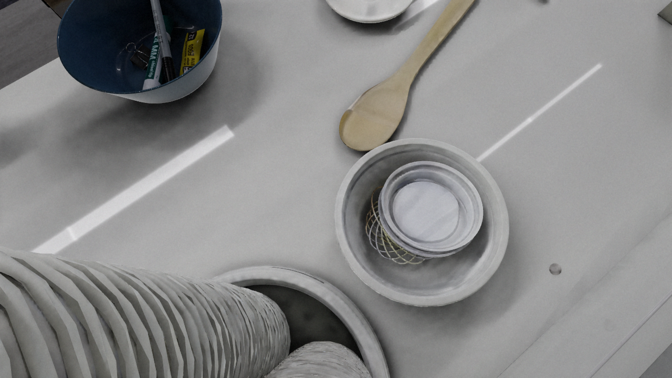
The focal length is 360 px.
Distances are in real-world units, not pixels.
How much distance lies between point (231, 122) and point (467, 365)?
0.351 m

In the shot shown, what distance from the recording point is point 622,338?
24.4 cm

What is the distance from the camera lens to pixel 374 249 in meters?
0.366

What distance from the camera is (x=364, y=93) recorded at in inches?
16.55

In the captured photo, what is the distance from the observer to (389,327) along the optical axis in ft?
1.131

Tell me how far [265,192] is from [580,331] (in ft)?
1.022

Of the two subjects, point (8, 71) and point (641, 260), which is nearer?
point (641, 260)

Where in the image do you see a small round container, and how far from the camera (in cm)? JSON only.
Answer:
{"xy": [418, 224], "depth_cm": 33.5}

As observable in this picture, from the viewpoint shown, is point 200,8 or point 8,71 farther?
point 8,71

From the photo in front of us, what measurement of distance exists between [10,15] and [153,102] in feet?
6.019

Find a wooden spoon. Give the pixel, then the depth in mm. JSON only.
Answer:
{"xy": [374, 119], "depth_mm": 412}

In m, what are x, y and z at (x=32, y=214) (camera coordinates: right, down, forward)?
(-0.327, 0.027, 0.392)

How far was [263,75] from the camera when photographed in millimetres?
443

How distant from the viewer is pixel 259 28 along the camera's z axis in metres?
0.468

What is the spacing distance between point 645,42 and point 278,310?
53.0 cm

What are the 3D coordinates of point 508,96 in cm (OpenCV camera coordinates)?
(20.2, -10.8, 42.4)

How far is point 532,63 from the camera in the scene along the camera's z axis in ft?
1.439

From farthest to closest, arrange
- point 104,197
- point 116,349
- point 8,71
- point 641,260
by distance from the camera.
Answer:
1. point 8,71
2. point 104,197
3. point 641,260
4. point 116,349

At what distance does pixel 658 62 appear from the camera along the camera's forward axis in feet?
1.425

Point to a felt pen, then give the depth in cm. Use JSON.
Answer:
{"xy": [154, 3], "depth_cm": 43.1}
